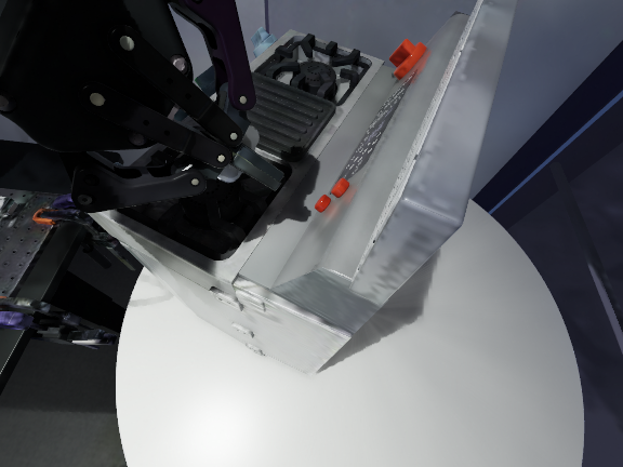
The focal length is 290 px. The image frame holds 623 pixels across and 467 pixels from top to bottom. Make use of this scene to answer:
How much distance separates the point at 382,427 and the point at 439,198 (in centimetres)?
54.2

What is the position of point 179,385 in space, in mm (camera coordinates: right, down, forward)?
(-229, 263, 503)

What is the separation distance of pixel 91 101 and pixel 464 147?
0.143 meters

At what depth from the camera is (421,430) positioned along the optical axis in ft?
1.630

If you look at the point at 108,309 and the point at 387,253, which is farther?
the point at 108,309

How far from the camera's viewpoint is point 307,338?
0.903ft

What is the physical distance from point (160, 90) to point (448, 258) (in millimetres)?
684

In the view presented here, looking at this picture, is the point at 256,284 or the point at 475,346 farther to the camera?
the point at 475,346

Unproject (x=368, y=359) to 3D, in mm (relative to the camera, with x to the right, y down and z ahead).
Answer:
(109, 240, 549)

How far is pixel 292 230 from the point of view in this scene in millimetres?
250

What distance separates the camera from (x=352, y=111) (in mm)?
341

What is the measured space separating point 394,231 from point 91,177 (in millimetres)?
134

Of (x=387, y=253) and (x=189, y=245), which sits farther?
(x=189, y=245)

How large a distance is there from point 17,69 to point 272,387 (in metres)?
0.527

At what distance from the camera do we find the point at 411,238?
0.313ft

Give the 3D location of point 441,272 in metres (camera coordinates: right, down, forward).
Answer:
(0.299, 0.090, 0.655)

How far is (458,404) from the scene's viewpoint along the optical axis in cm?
52.2

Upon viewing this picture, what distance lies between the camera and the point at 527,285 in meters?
0.656

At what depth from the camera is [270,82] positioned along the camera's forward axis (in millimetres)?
349

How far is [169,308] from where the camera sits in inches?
22.32

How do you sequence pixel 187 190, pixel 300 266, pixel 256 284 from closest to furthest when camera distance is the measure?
pixel 187 190
pixel 300 266
pixel 256 284

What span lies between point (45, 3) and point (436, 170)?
0.473ft

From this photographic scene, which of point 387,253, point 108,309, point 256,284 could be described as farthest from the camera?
point 108,309
